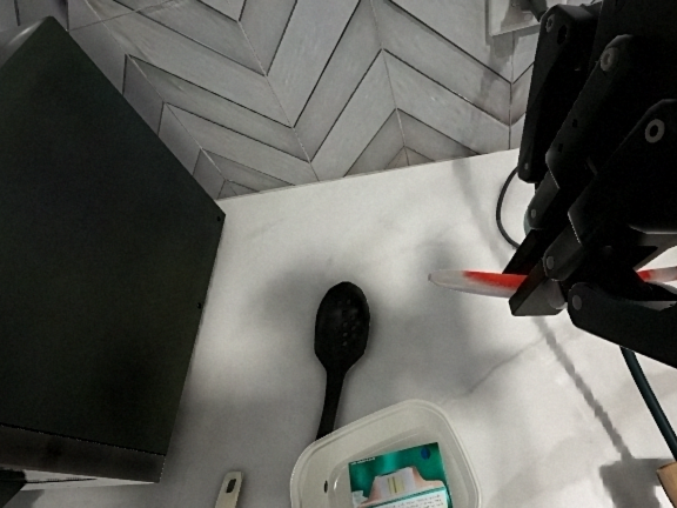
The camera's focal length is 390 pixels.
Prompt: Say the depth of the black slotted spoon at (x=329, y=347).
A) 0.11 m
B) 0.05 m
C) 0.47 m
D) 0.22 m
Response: C

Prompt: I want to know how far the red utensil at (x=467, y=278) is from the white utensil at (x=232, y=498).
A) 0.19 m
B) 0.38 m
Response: B

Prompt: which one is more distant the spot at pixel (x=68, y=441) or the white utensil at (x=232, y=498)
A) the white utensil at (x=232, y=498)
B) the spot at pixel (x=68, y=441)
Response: A

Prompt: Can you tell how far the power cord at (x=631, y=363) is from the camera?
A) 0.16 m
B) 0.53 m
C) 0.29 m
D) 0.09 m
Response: C

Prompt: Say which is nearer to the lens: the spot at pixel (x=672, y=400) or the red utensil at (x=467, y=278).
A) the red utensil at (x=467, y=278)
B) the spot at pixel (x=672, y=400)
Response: A

